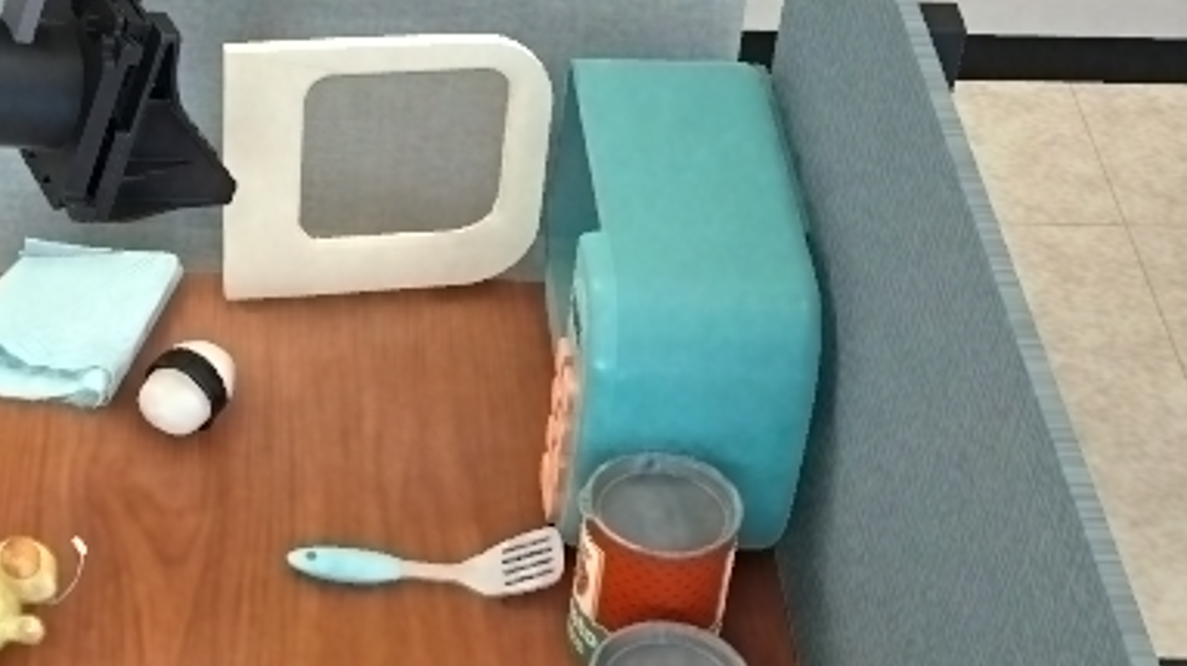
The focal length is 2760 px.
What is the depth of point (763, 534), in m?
1.235
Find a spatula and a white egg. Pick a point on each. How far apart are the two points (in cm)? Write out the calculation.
Spatula: pixel (485, 577), depth ≈ 124.4 cm
White egg: pixel (190, 382), depth ≈ 129.8 cm
Gap in the image plane ≈ 16.0 cm
Depth gap = 129.8 − 124.4 = 5.4 cm
Straight-line distance = √(gap in the image plane² + depth gap²) = √(16.0² + 5.4²) = 16.9 cm
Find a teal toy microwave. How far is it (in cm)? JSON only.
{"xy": [661, 236], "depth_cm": 119.5}
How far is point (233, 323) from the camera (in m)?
1.383
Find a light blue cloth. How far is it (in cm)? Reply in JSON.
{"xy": [38, 336], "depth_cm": 135.5}
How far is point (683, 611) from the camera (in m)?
1.165
